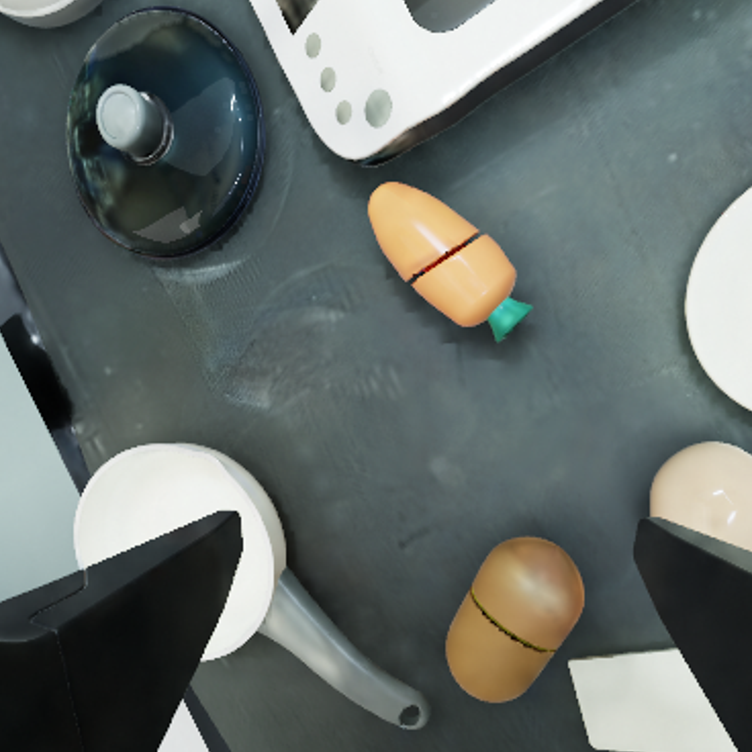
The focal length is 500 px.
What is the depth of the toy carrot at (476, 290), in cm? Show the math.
Real size ≈ 3.2 cm
Edges: (449, 318), (508, 259)
Apparent size = √((508 - 449)² + (318 - 259)²) = 83 px
Depth = focal length · real size / apparent size = 500 · 3.2 / 83 = 19.3 cm
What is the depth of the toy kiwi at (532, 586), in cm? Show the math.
Real size ≈ 4.0 cm
Edges: (505, 629), (559, 547)
Apparent size = √((559 - 505)² + (629 - 547)²) = 98 px
Depth = focal length · real size / apparent size = 500 · 4.0 / 98 = 20.4 cm
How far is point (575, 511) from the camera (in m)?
0.224
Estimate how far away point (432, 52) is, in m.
0.181
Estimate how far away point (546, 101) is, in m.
0.204
